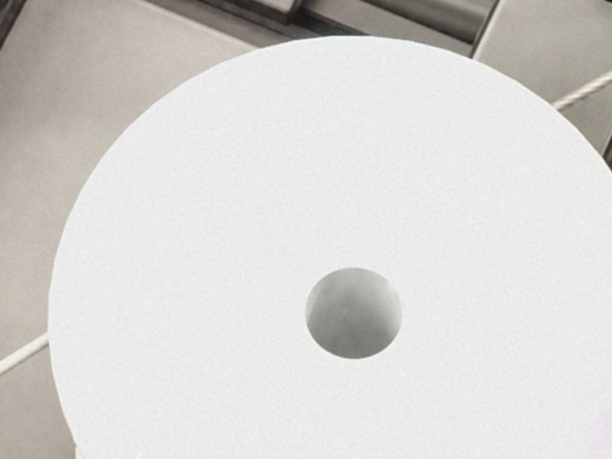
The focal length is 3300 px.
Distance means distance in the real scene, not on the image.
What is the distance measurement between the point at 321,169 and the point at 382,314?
2.8 cm

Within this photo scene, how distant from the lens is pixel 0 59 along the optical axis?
24.94 inches

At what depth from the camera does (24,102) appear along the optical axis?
0.630 meters

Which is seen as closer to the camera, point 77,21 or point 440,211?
point 440,211

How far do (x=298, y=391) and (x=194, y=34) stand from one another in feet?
0.420

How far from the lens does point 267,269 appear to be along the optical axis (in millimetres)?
534

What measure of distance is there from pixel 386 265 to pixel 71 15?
0.127 m

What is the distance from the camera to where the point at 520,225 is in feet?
1.762

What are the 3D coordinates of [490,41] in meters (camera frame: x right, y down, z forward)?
(0.035, -0.035, 0.619)

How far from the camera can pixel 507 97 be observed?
54.5 centimetres

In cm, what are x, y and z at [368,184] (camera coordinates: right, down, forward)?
(1.0, -0.7, 54.0)

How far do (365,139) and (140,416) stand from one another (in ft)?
0.196

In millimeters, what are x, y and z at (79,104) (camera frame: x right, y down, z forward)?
(-43, -24, 630)

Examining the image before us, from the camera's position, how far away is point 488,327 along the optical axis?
53.0 cm

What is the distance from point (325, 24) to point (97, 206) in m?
0.116

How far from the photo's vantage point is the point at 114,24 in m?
0.636

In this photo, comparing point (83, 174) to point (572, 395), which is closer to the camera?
point (572, 395)

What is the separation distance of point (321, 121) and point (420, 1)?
4.25 inches

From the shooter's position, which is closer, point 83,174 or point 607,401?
point 607,401

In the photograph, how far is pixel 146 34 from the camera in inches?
25.03

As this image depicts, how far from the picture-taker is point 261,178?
540 millimetres
